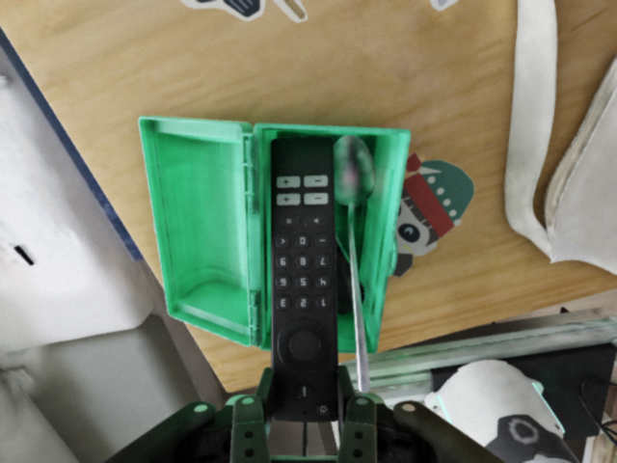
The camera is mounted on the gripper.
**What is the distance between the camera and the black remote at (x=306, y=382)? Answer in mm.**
169 mm.

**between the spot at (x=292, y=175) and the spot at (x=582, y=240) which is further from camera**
The spot at (x=582, y=240).

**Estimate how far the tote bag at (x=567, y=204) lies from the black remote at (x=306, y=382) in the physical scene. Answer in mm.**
200 mm.

